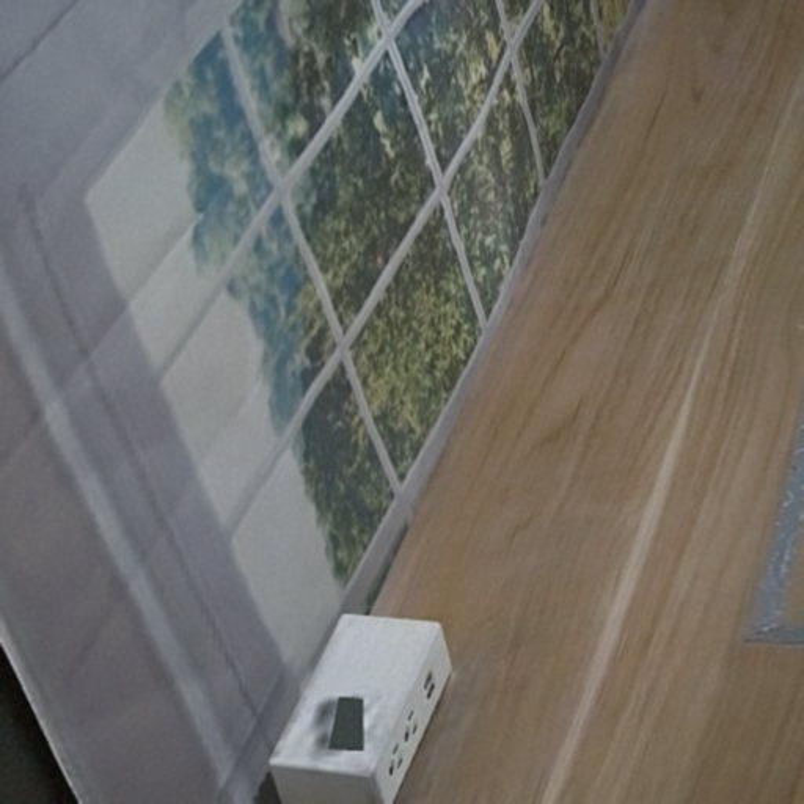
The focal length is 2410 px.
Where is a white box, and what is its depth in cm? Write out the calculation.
Position in the image: (376, 748)
Opposite edges: (304, 688), (422, 740)
Size in pixels = √((422 − 304)² + (740 − 688)²) = 129 px
True size ≈ 8.3 cm
Depth = focal length × true size ÷ size in pixels = 2410 × 8.3 ÷ 129 = 155.1 cm
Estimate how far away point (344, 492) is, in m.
1.68
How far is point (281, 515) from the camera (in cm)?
159.8
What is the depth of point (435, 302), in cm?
180.7
